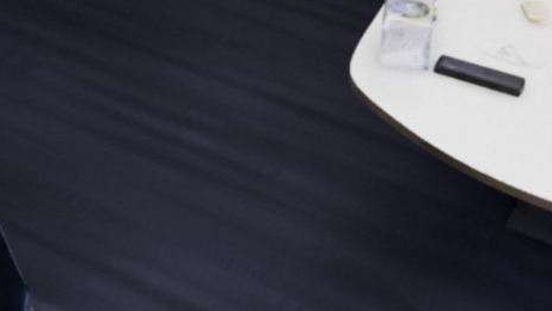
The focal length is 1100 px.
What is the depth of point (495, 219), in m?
3.145
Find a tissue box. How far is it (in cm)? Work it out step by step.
Location: (412, 14)
Edge pixels: (382, 28), (431, 32)
Apparent size = sqrt((431 - 382)**2 + (32 - 28)**2) = 49 px
Actual size ~ 10.7 cm
Depth = focal length * actual size / apparent size = 1100 * 10.7 / 49 = 240.2 cm
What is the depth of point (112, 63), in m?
3.638
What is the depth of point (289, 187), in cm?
323.9
